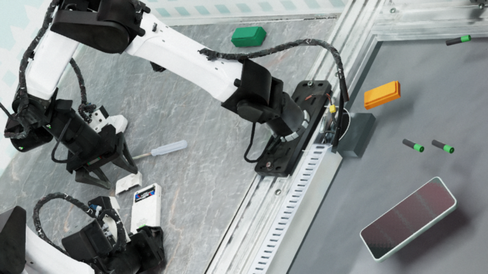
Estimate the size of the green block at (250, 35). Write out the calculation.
Real size ~ 6.8 cm
Opposite edges: (231, 37), (265, 35)
Size in the image = sqrt((265 - 231)**2 + (37 - 35)**2) = 34 px
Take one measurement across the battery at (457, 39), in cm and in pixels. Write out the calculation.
Real size ~ 4.4 cm
Opposite edges: (445, 43), (470, 37)
Size in the image = sqrt((470 - 445)**2 + (43 - 37)**2) = 26 px
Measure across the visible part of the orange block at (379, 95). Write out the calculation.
Real size ~ 6.5 cm
Opposite edges: (364, 101), (400, 87)
Size in the image = sqrt((400 - 364)**2 + (101 - 87)**2) = 39 px
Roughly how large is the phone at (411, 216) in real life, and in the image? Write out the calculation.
Real size ~ 15.1 cm
Opposite edges: (367, 248), (449, 190)
Size in the image = sqrt((449 - 367)**2 + (248 - 190)**2) = 100 px
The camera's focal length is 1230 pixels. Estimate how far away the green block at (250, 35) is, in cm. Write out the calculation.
Depth = focal length * real size / size in the image = 1230 * 6.8 / 34 = 246.0 cm
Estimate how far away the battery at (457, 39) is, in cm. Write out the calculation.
Depth = focal length * real size / size in the image = 1230 * 4.4 / 26 = 208.2 cm
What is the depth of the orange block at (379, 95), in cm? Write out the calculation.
Depth = focal length * real size / size in the image = 1230 * 6.5 / 39 = 205.0 cm
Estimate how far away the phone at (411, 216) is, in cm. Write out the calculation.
Depth = focal length * real size / size in the image = 1230 * 15.1 / 100 = 185.7 cm
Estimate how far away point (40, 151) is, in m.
2.568
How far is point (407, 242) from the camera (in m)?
1.828
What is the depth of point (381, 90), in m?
2.061
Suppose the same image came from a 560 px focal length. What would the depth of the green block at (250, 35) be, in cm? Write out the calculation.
Depth = focal length * real size / size in the image = 560 * 6.8 / 34 = 112.0 cm
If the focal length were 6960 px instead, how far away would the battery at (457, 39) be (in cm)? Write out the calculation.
Depth = focal length * real size / size in the image = 6960 * 4.4 / 26 = 1177.8 cm
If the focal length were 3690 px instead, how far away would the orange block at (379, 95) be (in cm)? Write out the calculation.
Depth = focal length * real size / size in the image = 3690 * 6.5 / 39 = 615.0 cm
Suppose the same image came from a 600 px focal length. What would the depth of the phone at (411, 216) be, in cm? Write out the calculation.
Depth = focal length * real size / size in the image = 600 * 15.1 / 100 = 90.6 cm
